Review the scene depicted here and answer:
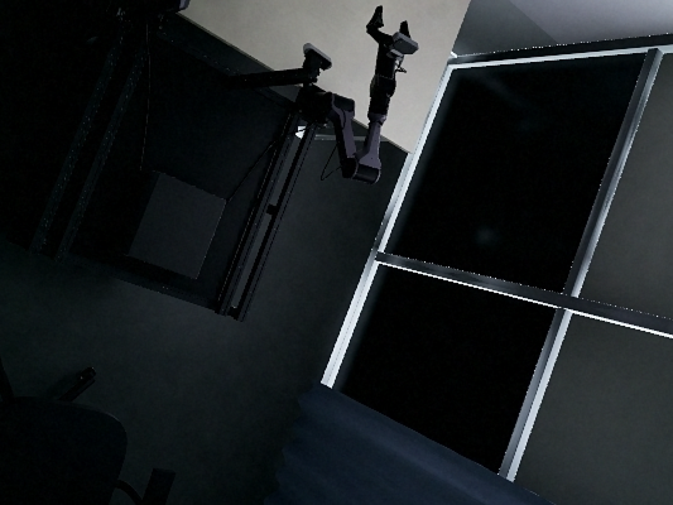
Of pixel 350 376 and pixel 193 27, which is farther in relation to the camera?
pixel 350 376

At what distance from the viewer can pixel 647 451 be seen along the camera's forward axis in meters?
2.291

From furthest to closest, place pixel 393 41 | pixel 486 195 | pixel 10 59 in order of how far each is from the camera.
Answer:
pixel 486 195 → pixel 10 59 → pixel 393 41

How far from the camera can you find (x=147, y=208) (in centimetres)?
215.0

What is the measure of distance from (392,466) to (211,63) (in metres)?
1.677

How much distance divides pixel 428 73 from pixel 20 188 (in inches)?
58.73

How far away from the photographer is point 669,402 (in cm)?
228.9

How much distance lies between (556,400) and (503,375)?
24.6 cm

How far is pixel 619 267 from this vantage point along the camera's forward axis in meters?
2.593

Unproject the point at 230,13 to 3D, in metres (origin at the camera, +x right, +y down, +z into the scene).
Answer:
(-0.320, -0.722, 2.252)

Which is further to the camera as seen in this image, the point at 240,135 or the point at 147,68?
the point at 240,135

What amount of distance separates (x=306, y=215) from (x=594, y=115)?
4.271 feet

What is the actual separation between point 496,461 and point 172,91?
169.7 centimetres

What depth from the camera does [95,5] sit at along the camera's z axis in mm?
2752

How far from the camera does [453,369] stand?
117.80 inches

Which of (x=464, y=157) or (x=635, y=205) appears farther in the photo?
(x=464, y=157)

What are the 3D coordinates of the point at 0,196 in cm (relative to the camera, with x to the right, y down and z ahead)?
(-118.5, -19.8, 265.1)

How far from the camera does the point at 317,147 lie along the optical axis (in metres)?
3.369

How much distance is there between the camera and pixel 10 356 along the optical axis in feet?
9.059

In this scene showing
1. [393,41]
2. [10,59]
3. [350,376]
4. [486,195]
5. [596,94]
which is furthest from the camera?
[350,376]

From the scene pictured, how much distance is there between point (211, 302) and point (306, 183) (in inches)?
43.83

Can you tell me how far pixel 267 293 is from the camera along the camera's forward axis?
10.926 feet

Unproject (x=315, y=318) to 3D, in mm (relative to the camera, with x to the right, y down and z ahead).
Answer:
(-101, 311, 3495)
